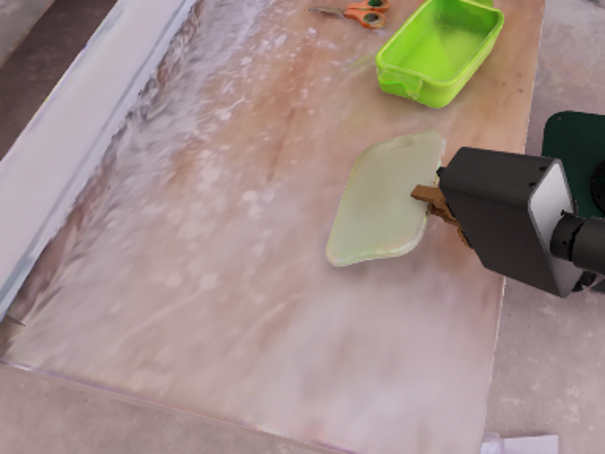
<question>How far off is the frosted box lid at pixel (372, 205) from whoever took this picture (inches)?</question>
<answer>about 21.7 inches</answer>
<question>camera to the orange scissors at pixel (375, 11) distance pls
I need it in inches.</question>
<answer>about 31.1 inches</answer>
<question>What is the distance between the orange scissors at pixel (375, 11) and the frosted box lid at pixel (372, 205), measured point to point (inches)?</question>
<answer>about 14.7 inches</answer>
<question>Estimate the true distance between the surface at (391, 369) and the surface at (528, 32). I need it in inches.</question>
<answer>about 21.1 inches</answer>
<question>Which is closer to where the photo was taken from, the surface at (347, 191) or the green plastic container at pixel (418, 65)?</question>
<answer>the surface at (347, 191)</answer>
<question>which one closer to camera, the surface at (33, 293) or the surface at (136, 95)?</question>
<answer>the surface at (33, 293)</answer>
